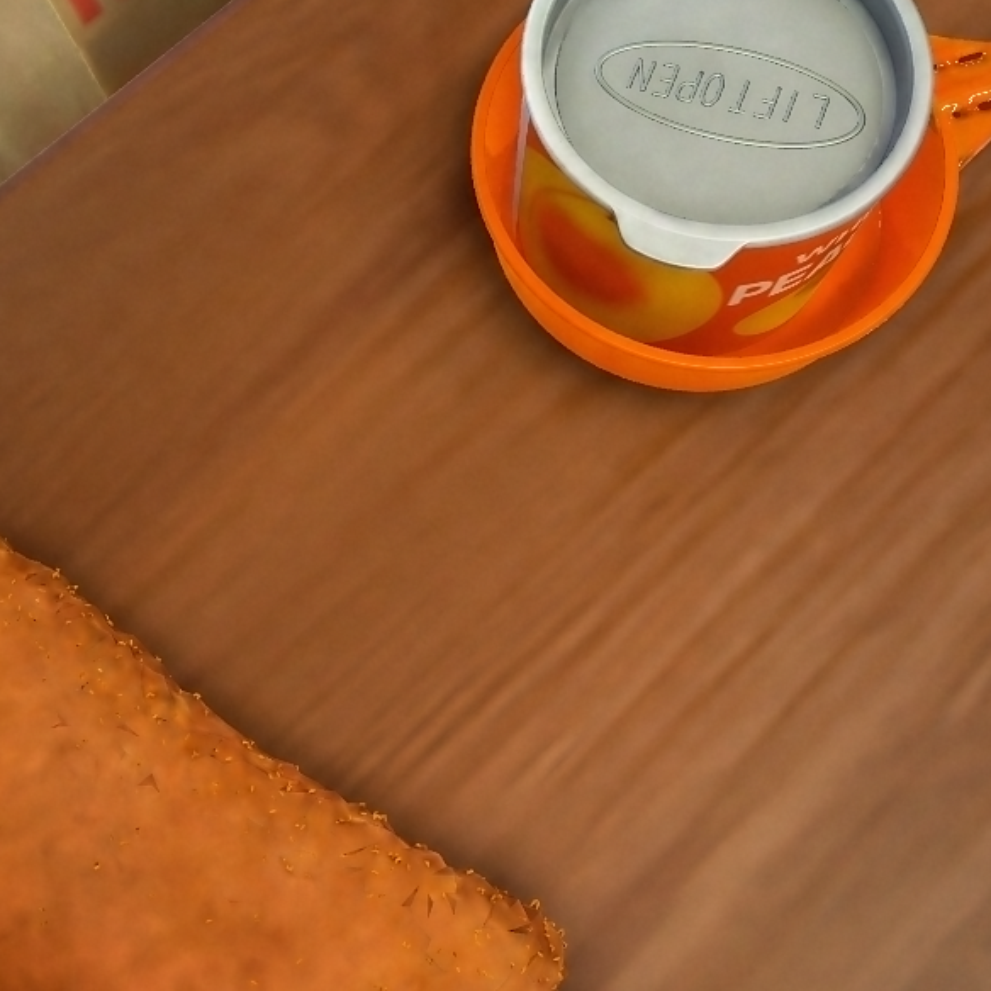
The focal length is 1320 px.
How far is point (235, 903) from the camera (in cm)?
21.7
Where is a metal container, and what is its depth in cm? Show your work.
Location: (674, 60)
Endpoints: (538, 135), (915, 5)
Size in the image = √((915 - 538)² + (135 - 5)²) = 399 px
Physical size ≈ 6.6 cm
Depth = focal length · physical size / size in the image = 1320 · 6.6 / 399 = 21.8 cm
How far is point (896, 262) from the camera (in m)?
0.251
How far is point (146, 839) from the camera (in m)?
0.216
